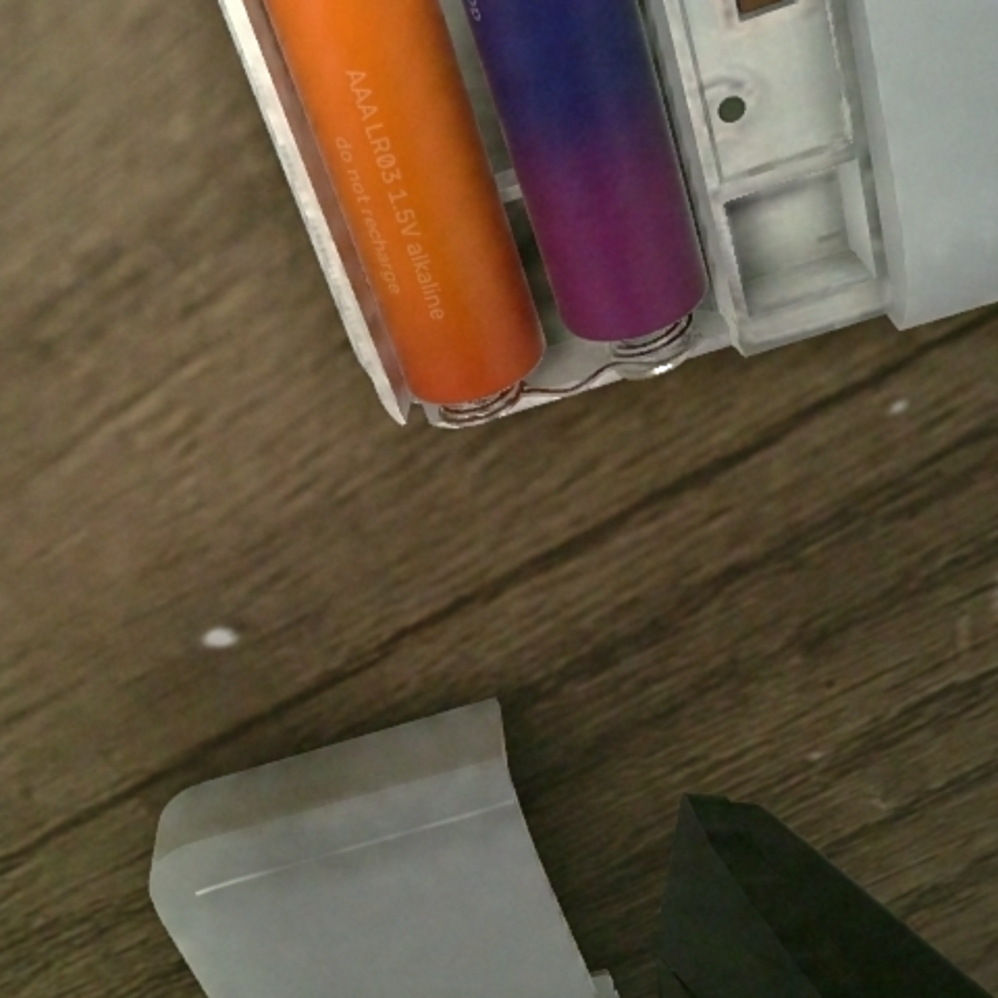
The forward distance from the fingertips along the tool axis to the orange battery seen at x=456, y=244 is 2 cm.
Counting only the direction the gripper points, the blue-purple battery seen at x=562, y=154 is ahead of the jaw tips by 2 cm.
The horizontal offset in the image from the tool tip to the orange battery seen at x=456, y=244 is 1 cm right.
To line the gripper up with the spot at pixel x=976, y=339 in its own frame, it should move 5 cm right and 2 cm up.
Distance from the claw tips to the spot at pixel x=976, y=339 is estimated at 7 cm.
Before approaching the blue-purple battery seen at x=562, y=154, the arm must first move 2 cm right and 4 cm up.
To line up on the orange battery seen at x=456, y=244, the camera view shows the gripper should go up.
